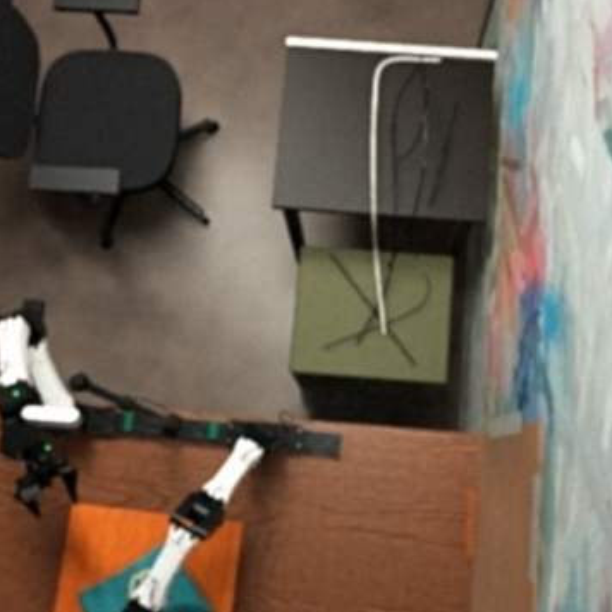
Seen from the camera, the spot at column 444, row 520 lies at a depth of 7.0 feet.
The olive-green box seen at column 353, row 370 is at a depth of 8.1 feet.
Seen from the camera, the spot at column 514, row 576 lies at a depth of 5.4 feet.
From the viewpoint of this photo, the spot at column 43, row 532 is 7.1 feet away.
